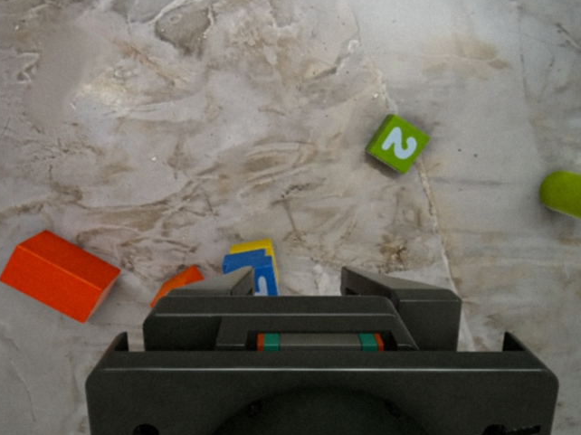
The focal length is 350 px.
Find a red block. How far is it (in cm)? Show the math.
Location: (65, 268)
Opposite edges: (13, 250), (104, 298)
Size in pixels = √((104 - 13)² + (298 - 250)²) = 103 px
True size ≈ 6.2 cm
Distance from the camera = focal length × true size / size in pixels = 350 × 6.2 / 103 = 21.1 cm
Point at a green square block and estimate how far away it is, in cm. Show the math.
Location: (392, 148)
Opposite edges: (377, 130), (417, 156)
Size in pixels = √((417 - 377)² + (156 - 130)²) = 48 px
True size ≈ 3.0 cm
Distance from the camera = focal length × true size / size in pixels = 350 × 3.0 / 48 = 21.9 cm
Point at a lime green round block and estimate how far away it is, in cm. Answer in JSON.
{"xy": [564, 195], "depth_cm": 22.1}
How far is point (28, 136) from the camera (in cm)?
22.9
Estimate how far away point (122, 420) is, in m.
0.07
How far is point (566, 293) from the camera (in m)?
0.26
